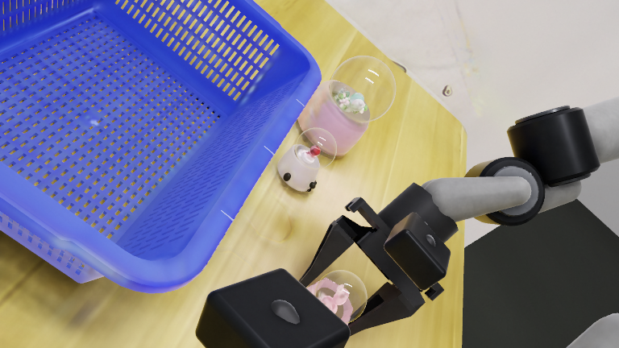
1. Depth to the small white snow globe located at (x=296, y=163), please. I need it in centimetres.
53.5
2. So how far away from us is the point at (x=205, y=93) in this picture in centimetres?
53.7
3. Does the camera see the point at (x=184, y=247) at a greater distance than the blue plastic basket located at (x=246, y=133)?
Nope.
